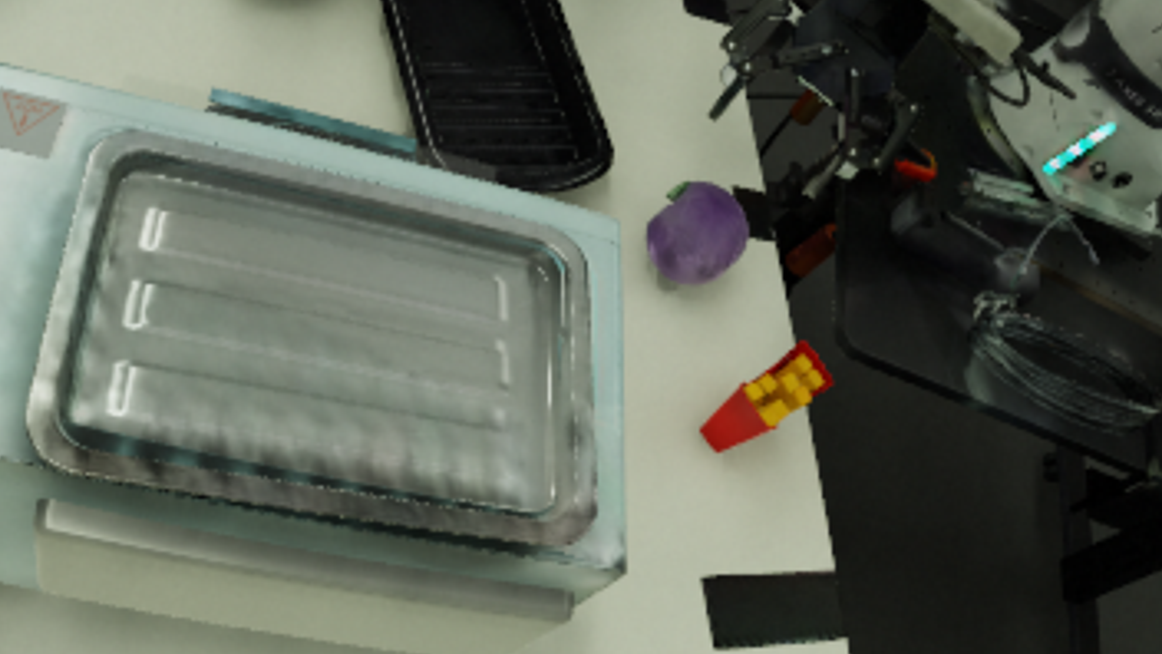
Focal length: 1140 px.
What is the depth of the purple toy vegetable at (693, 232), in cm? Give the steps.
Actual size ≈ 7.6 cm
Opposite edges: (647, 232), (749, 232)
Apparent size = 749 - 647 = 102 px
Depth = focal length · actual size / apparent size = 1140 · 7.6 / 102 = 84.9 cm
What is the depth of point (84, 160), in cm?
43.2
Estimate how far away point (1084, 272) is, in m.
1.011
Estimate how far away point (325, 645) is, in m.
0.597
